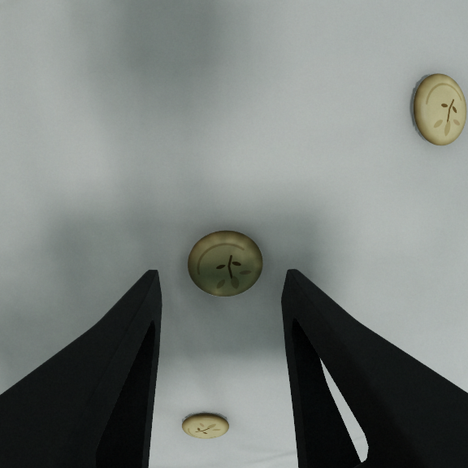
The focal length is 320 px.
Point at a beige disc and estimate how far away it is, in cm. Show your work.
Location: (227, 266)
Opposite edges: (187, 263), (263, 263)
Size in pixels = 263 − 187 = 76 px
Actual size ≈ 2.5 cm
Depth = focal length × actual size ÷ size in pixels = 320 × 2.5 ÷ 76 = 10.5 cm
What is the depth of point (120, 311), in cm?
6.5
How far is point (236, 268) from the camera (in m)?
0.101
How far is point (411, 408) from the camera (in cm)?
3.4
